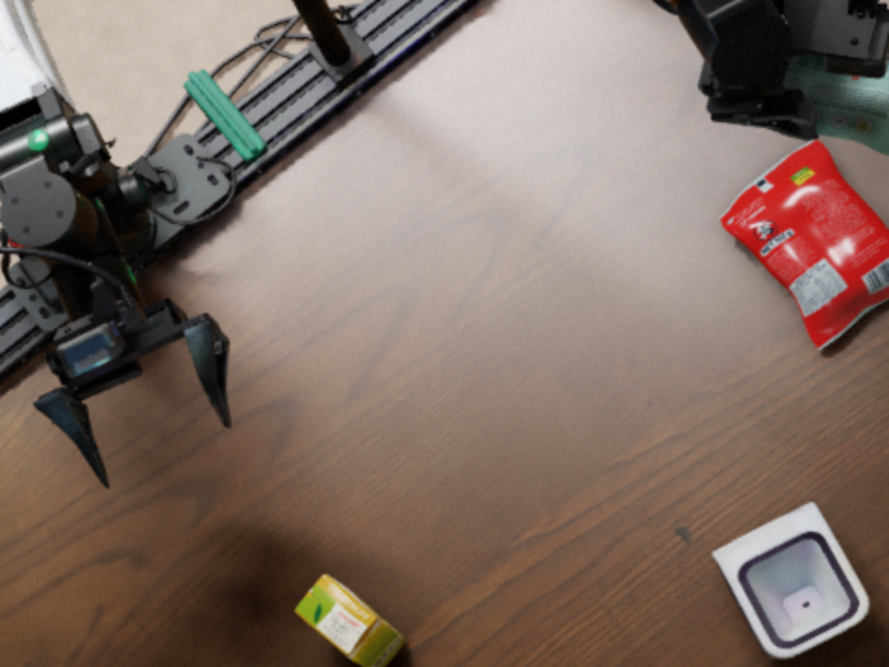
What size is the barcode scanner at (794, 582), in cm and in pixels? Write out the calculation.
Physical span ≈ 9.1 cm
Edge pixels: (739, 610), (846, 557)
Span in pixels = √((846 - 739)² + (610 - 557)²) = 119 px
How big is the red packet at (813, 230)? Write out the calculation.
Physical span ≈ 14.5 cm
Edge pixels: (767, 170), (874, 307)
Span in pixels = √((874 - 767)² + (307 - 170)²) = 174 px
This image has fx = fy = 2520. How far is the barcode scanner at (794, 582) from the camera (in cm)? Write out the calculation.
Depth = focal length · physical span / span in pixels = 2520 · 9.1 / 119 = 192.7 cm
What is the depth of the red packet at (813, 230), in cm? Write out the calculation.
Depth = focal length · physical span / span in pixels = 2520 · 14.5 / 174 = 210.0 cm
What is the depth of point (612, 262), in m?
2.081
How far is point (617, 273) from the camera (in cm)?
207.8
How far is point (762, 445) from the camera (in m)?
2.016
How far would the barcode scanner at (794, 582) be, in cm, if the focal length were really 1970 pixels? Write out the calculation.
Depth = focal length · physical span / span in pixels = 1970 · 9.1 / 119 = 150.6 cm
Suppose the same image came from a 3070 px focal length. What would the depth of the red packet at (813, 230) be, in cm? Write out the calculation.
Depth = focal length · physical span / span in pixels = 3070 · 14.5 / 174 = 255.8 cm
